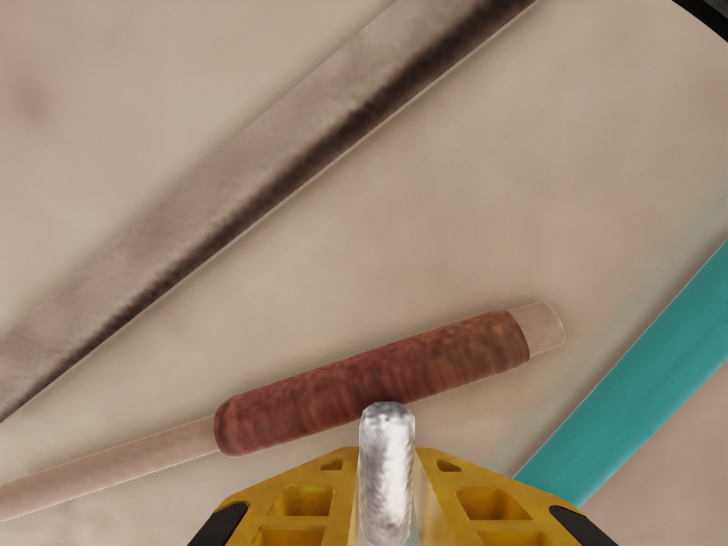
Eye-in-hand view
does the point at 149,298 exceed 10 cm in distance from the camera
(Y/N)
N.
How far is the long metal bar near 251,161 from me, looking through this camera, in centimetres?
7.1 cm.
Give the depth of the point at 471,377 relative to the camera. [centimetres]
7.7 cm.
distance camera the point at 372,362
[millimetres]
81 mm.
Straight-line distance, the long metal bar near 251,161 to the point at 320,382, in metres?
0.058 m.
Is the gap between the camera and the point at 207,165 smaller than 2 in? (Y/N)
N.
